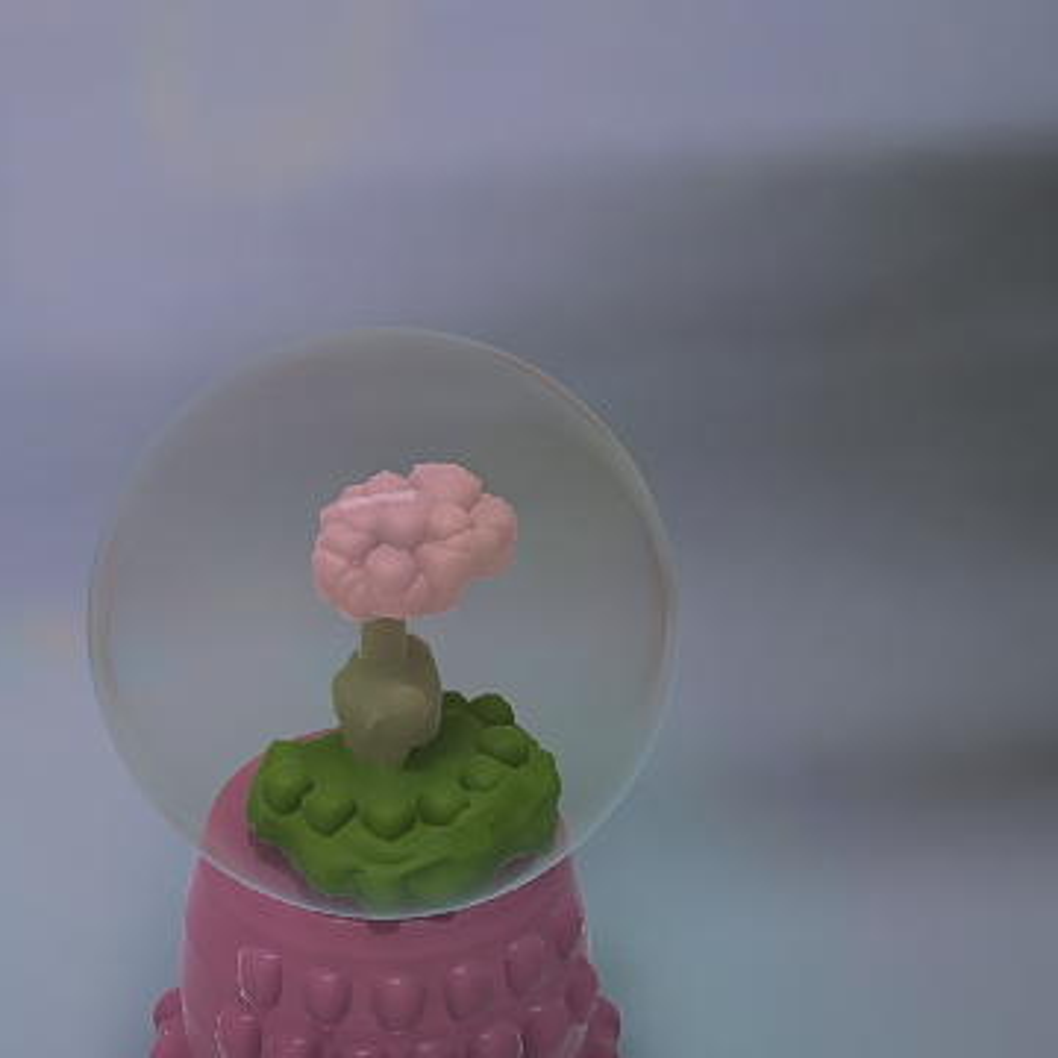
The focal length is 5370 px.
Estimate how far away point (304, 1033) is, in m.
0.41
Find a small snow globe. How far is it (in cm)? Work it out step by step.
Position in the image: (409, 730)
Endpoints: (94, 692), (673, 692)
Apparent size = 673 - 94 = 579 px
Actual size: about 4.3 cm
Distance = focal length * actual size / apparent size = 5370 * 4.3 / 579 = 39.9 cm
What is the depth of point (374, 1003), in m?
0.41
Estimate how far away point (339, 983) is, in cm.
40.7
